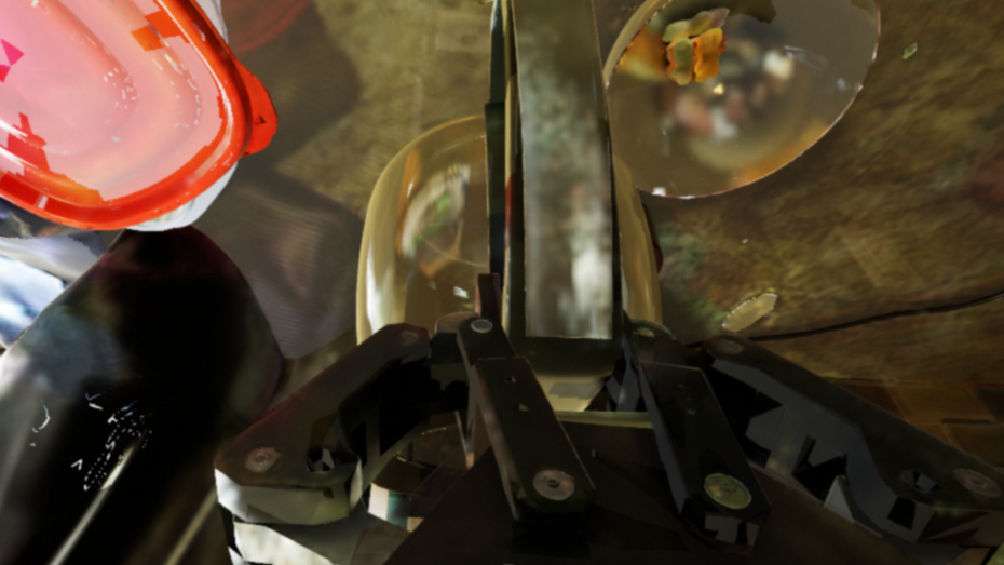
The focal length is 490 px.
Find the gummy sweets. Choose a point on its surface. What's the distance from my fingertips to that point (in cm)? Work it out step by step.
Where the fingertips would meet: pixel (533, 301), depth ≈ 17.2 cm
Gummy sweets: pixel (710, 41), depth ≈ 25.4 cm
Ahead = object depth − fingertip depth = 25.4 − 17.2 = 8.2 cm
Right of the fingertips ≈ 10.5 cm
Down from the fingertips ≈ -13.3 cm
Distance = √(ahead² + right² + down²) = √(8.2² + 10.5² + (-13.3)²) = 18.8 cm
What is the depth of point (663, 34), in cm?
26.8
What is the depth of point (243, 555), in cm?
8.3
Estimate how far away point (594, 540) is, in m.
0.071
